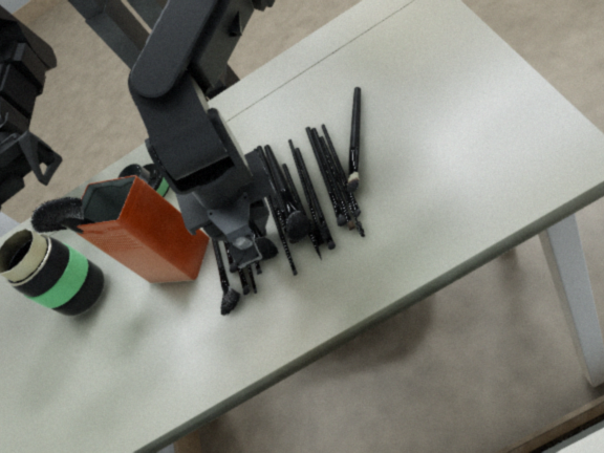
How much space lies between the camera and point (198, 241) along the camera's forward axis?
74.9cm

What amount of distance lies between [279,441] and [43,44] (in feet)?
3.384

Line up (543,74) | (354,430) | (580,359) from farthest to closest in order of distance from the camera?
(543,74) > (354,430) > (580,359)

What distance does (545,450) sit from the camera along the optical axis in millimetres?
1104

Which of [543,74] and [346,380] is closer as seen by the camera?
[346,380]

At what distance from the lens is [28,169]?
3.137 ft

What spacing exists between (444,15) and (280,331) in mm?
490

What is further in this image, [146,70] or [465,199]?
[465,199]

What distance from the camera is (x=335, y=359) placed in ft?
4.733

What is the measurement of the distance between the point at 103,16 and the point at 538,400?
44.64 inches

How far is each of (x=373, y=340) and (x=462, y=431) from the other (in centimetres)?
31.2

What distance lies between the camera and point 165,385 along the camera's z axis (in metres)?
0.673

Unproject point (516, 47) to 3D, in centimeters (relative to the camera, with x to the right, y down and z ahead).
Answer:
(65.2, -54.4, 171.0)

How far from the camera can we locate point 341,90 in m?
0.806

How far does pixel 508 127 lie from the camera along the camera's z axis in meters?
0.632

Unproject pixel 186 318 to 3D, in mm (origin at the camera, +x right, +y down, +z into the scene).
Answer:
(-141, 112, 714)

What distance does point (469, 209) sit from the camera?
1.968ft
